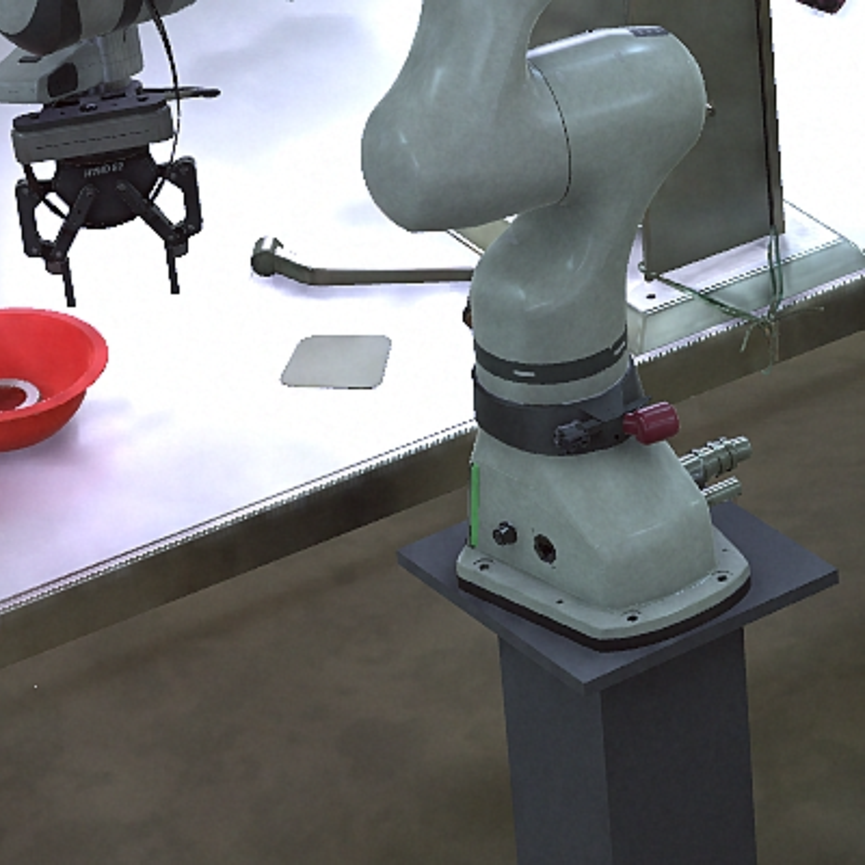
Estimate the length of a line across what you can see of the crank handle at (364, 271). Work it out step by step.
True span ≈ 15.9 cm
Endpoints: (253, 255), (441, 283)
Apparent span = √((441 − 253)² + (283 − 255)²) = 190 px
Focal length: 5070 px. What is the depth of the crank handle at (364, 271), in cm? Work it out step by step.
Distance from the camera = focal length × true span / apparent span = 5070 × 15.9 / 190 = 424.3 cm
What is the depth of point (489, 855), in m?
4.78
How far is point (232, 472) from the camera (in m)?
3.88
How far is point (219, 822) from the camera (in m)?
4.88
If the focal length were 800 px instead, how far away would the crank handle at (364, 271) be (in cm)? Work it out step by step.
Distance from the camera = focal length × true span / apparent span = 800 × 15.9 / 190 = 66.9 cm
